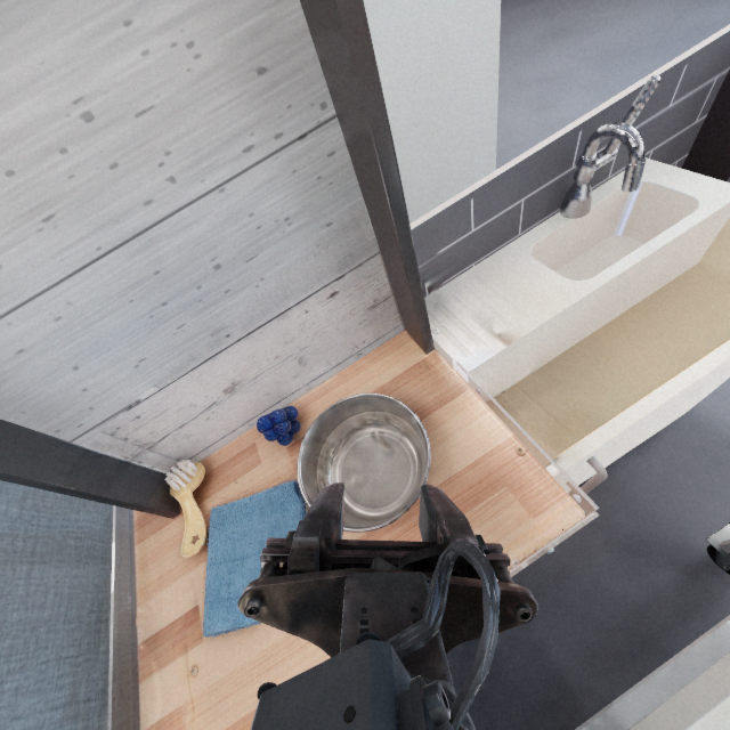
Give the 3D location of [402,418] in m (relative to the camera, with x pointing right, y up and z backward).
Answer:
(0.036, -0.051, -0.314)

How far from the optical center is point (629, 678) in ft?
1.778

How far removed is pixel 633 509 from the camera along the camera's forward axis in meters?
0.654

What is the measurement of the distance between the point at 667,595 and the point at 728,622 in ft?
0.626

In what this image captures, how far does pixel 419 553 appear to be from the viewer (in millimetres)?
120

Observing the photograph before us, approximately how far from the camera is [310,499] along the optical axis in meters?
0.276

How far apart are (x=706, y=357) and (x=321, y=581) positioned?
1.519 ft

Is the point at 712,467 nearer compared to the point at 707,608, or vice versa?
the point at 707,608

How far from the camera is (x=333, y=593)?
11.2cm

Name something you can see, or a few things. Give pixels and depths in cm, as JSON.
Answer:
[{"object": "blue grapes", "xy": [274, 422], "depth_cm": 33.8}, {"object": "silver bowl", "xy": [358, 456], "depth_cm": 32.9}, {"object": "yellow brush", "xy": [196, 470], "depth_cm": 36.2}]

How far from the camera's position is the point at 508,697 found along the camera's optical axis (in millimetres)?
571

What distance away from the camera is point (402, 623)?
93 mm

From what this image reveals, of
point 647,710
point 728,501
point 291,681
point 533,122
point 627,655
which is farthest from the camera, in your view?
point 533,122

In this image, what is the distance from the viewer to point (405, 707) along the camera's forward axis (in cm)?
5.1

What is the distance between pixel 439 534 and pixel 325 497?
0.184 ft

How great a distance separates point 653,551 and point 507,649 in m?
0.330

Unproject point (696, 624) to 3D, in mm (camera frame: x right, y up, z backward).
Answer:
(560, -438, -551)
